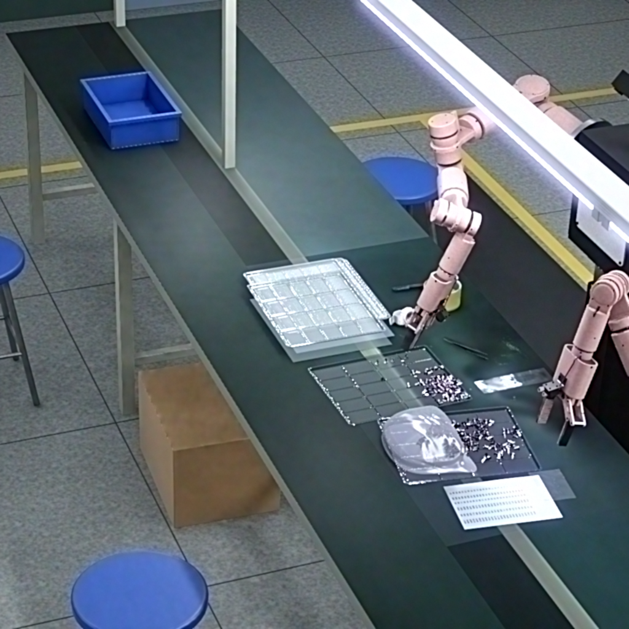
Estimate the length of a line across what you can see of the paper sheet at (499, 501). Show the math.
Real size ≈ 20.8 cm
Edges: (454, 507), (550, 496)
Size in the image = √((550 - 454)² + (507 - 496)²) = 97 px
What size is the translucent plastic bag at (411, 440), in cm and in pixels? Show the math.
Real size ≈ 17.2 cm
Edges: (382, 442), (460, 438)
Size in the image = √((460 - 382)² + (442 - 438)²) = 78 px
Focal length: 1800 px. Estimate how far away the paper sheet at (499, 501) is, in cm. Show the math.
Distance from the camera = focal length · real size / size in the image = 1800 · 20.8 / 97 = 386.0 cm
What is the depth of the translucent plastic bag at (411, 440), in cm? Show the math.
Distance from the camera = focal length · real size / size in the image = 1800 · 17.2 / 78 = 396.9 cm
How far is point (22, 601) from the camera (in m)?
4.58
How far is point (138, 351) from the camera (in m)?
5.63
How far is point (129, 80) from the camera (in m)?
5.37
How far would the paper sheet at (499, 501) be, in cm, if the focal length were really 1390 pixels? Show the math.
Distance from the camera = focal length · real size / size in the image = 1390 · 20.8 / 97 = 298.1 cm
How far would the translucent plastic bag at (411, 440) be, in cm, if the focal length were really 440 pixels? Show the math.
Distance from the camera = focal length · real size / size in the image = 440 · 17.2 / 78 = 97.0 cm
